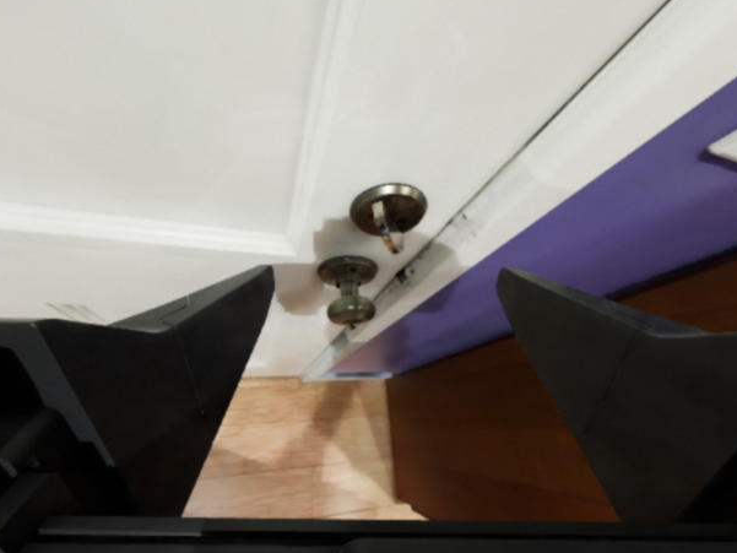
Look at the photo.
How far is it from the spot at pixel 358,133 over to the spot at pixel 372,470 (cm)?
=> Just about 118.7 centimeters.
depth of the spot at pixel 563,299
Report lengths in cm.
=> Around 8.0 centimeters.
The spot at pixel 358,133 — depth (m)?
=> The depth is 0.165 meters.
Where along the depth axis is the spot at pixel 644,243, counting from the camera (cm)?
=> Somewhere near 32.3 centimeters.
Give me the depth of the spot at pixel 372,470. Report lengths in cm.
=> Roughly 107.1 centimeters.
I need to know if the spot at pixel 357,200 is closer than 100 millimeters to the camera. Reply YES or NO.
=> NO
